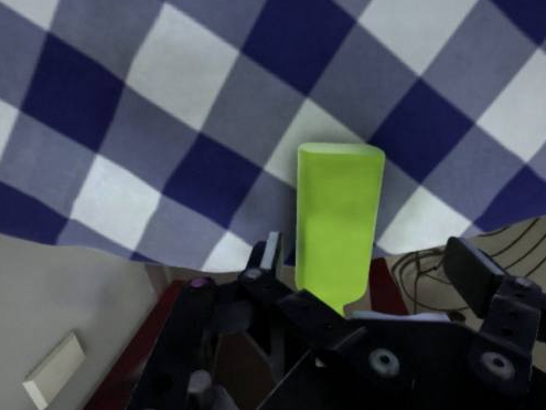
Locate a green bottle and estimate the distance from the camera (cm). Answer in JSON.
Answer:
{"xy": [334, 206], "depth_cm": 13.9}

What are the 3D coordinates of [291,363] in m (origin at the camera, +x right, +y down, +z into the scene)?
(0.007, 0.051, 0.095)

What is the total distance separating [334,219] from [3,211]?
19.1 centimetres

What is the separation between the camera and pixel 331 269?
6.06 inches

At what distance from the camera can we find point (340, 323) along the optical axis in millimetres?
80

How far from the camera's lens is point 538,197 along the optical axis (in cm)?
15.6

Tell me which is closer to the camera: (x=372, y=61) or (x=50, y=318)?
(x=372, y=61)

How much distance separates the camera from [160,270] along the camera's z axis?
3.459 ft

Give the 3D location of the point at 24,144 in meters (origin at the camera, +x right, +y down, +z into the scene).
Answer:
(-0.130, -0.032, 0.175)

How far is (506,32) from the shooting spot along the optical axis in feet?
0.43

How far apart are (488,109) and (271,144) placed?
0.382 ft

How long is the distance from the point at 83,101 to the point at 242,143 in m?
0.08

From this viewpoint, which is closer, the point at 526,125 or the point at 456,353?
the point at 456,353

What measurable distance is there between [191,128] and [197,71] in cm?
2.9

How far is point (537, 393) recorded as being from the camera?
6.3 centimetres

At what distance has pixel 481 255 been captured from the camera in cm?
12.1

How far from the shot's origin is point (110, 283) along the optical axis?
32.33 inches

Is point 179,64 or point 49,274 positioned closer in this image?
point 179,64
